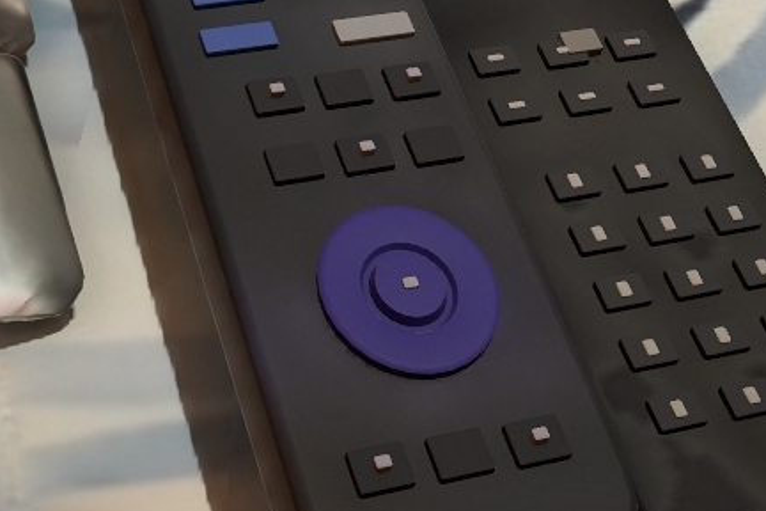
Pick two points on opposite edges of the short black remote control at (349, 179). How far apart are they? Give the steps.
Actual size ~ 4.3 cm
Edges: (186, 228), (482, 140)
Apparent size = sqrt((482 - 186)**2 + (228 - 140)**2) = 309 px
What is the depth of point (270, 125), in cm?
24.3
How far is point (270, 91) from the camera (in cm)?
24.4
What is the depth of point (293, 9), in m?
0.258
